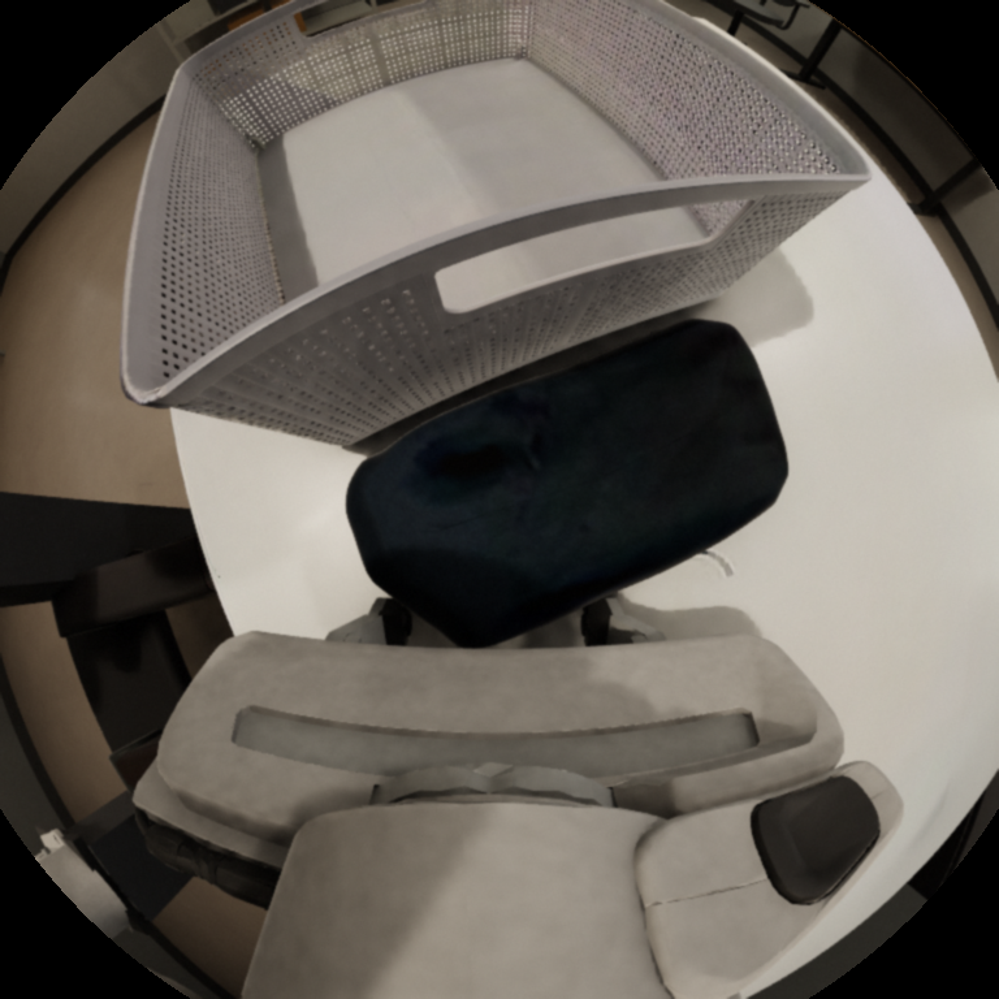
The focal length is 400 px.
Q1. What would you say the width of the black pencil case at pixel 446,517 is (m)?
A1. 0.088

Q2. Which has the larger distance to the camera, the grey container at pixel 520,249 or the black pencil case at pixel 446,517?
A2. grey container

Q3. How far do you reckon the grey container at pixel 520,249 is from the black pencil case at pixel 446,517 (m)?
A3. 0.161

